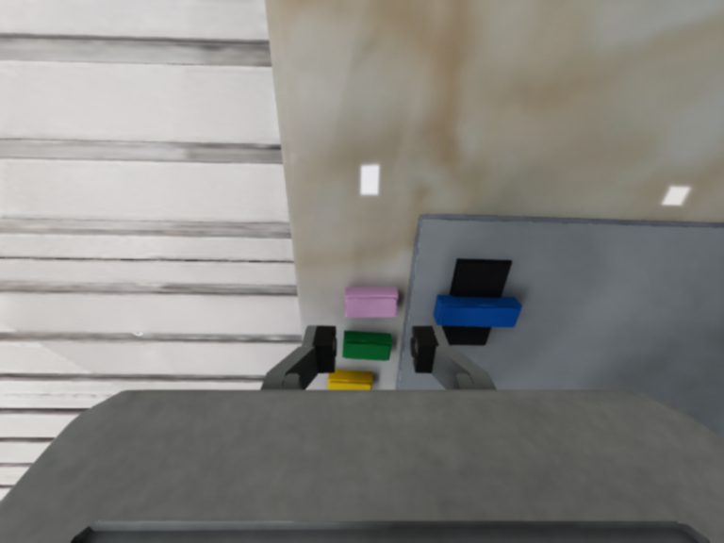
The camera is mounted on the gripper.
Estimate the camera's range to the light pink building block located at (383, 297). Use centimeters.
16.7cm
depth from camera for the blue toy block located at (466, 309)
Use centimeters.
16.4cm
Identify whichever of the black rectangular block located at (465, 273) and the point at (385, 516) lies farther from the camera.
The black rectangular block located at (465, 273)
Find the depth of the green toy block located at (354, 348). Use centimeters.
18.4cm
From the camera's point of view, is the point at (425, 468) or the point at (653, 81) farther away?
The point at (653, 81)
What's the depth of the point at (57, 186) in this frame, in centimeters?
14.6cm
